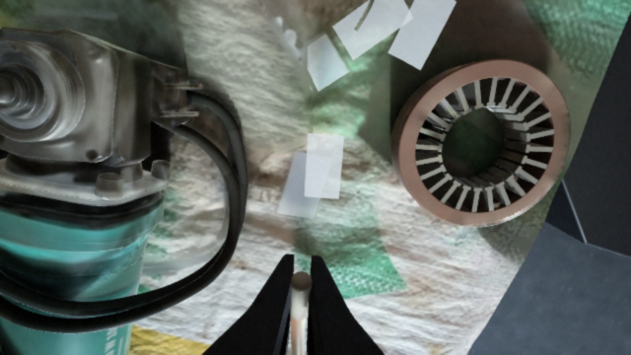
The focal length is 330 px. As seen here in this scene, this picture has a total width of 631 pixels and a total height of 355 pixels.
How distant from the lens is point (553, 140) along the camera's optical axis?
17.8 cm

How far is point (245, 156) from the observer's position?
0.675ft

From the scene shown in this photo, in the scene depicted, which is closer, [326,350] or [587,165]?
[326,350]

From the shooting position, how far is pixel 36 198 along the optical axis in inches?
5.94

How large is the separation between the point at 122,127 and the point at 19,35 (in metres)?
0.052

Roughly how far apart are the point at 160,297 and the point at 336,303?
142 mm

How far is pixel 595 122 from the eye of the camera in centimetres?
24.9

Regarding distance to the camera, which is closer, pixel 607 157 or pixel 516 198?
pixel 516 198

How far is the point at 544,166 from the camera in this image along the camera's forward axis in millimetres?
181

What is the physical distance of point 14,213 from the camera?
15.1 centimetres

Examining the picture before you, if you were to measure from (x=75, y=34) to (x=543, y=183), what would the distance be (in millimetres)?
244

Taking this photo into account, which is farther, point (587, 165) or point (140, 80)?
point (587, 165)

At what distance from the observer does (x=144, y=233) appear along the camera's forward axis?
0.187m

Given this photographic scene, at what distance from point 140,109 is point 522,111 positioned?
7.73 inches

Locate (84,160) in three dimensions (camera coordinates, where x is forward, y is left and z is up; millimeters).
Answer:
(150, 105, 8)

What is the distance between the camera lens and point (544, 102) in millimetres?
174

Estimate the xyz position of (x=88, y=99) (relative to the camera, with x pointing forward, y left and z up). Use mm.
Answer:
(144, 98, 34)
